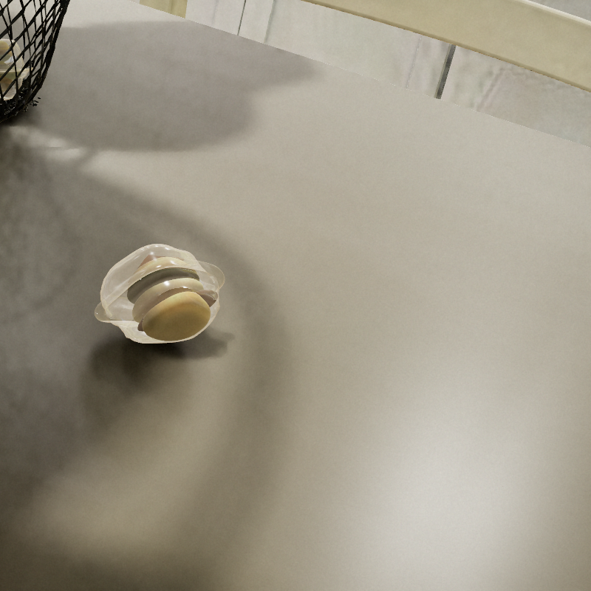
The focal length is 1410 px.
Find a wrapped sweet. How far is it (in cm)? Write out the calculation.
Location: (154, 312)
Edge pixels: (109, 269), (211, 322)
Size in pixels = sqrt((211 - 109)^2 + (322 - 269)^2) = 115 px
Real size: about 4.2 cm
Depth = focal length * real size / size in pixels = 1410 * 4.2 / 115 = 51.5 cm
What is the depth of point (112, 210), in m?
0.616
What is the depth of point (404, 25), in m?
1.033
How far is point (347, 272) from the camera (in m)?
0.601
